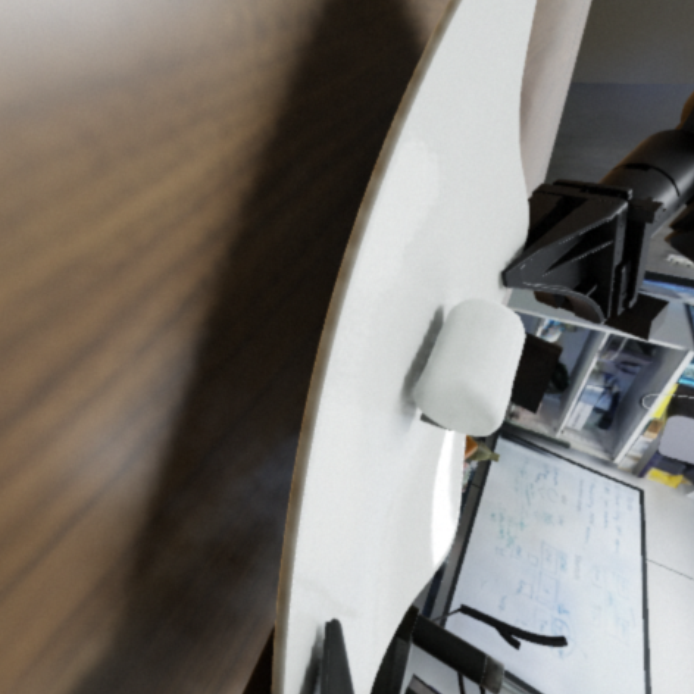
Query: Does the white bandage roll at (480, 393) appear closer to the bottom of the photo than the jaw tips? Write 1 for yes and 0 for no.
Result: 0
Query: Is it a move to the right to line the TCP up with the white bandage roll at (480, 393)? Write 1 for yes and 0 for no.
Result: 1
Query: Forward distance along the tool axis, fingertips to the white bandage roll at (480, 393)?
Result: 5.2 centimeters
